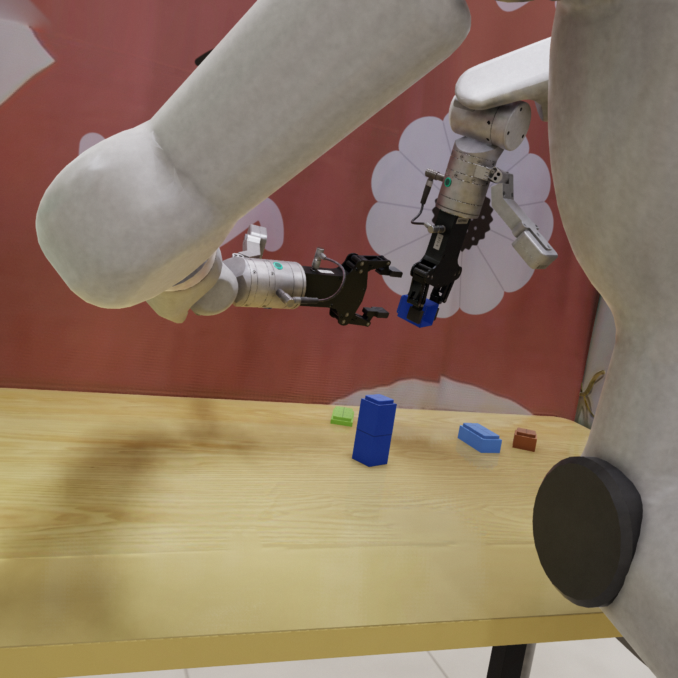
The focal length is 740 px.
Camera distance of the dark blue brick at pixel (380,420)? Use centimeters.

Approximately 88.9 centimetres.

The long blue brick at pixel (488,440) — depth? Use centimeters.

Roughly 102.2 centimetres.

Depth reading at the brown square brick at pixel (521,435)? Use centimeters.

106.8 centimetres from the camera.

